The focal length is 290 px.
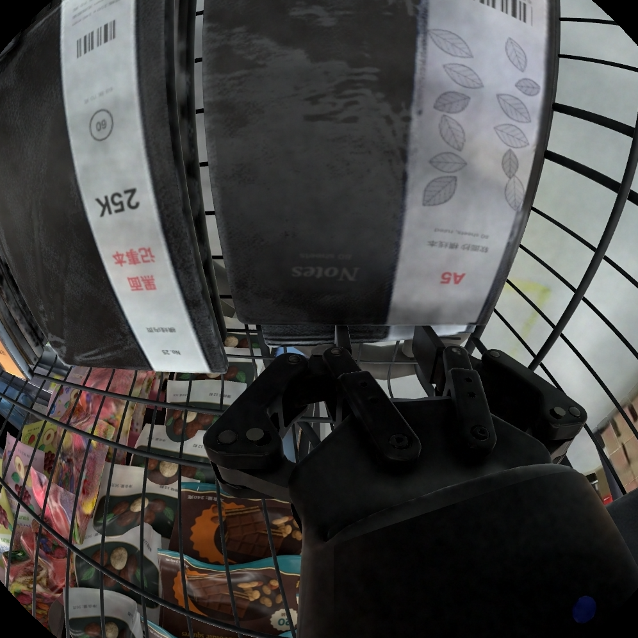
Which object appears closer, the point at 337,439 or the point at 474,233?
the point at 337,439

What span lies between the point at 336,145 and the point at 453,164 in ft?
0.16

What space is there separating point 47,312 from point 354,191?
0.20 metres

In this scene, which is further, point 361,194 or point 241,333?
point 241,333

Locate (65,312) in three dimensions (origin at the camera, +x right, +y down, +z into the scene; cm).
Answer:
(-15.9, -0.3, 13.0)

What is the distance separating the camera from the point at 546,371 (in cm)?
12.1

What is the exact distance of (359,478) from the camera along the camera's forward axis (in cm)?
6.5

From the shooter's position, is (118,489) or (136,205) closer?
(136,205)

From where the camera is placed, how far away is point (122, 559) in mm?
188

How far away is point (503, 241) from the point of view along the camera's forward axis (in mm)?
117

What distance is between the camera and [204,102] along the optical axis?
0.08m

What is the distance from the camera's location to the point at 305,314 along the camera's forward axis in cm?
14.5

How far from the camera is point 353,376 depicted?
9.8cm

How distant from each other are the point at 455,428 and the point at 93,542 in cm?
37.7

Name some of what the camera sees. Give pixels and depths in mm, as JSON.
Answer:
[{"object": "black shopping cart", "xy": [166, 458], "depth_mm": 161}]

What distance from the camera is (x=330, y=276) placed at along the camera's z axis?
0.13 m

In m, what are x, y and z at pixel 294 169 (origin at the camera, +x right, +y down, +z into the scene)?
(-0.009, -0.057, 0.099)

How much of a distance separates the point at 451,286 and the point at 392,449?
97 millimetres
